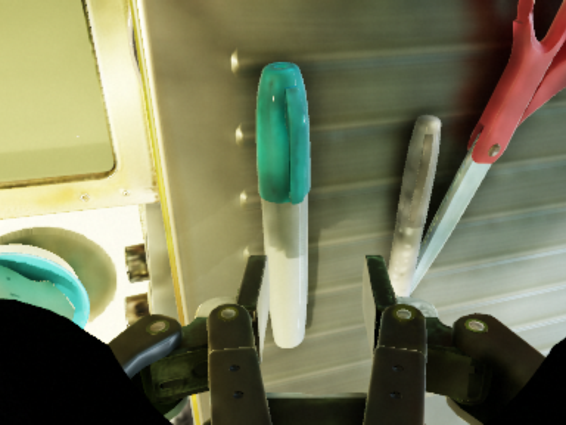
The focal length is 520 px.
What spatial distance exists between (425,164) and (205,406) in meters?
0.170

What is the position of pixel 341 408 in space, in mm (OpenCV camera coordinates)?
(13, 43, 114)

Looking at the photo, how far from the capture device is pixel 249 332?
0.452 ft

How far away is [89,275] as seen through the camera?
509mm

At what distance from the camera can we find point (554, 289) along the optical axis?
304 millimetres

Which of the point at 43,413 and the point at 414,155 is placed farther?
the point at 414,155

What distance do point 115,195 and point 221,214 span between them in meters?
0.208

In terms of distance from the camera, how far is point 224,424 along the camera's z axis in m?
0.101

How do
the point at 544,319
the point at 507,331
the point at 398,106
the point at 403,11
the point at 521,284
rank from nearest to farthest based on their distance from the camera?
the point at 507,331 < the point at 403,11 < the point at 398,106 < the point at 521,284 < the point at 544,319

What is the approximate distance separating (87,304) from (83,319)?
20 mm

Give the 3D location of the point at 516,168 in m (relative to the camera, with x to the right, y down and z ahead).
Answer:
(0.114, -0.021, 0.248)

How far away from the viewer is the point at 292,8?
0.185m

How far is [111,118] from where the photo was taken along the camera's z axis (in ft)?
1.215

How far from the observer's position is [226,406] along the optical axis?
0.347ft

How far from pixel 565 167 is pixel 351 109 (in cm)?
12.6

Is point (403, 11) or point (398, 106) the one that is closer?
point (403, 11)

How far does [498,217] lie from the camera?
26.1cm
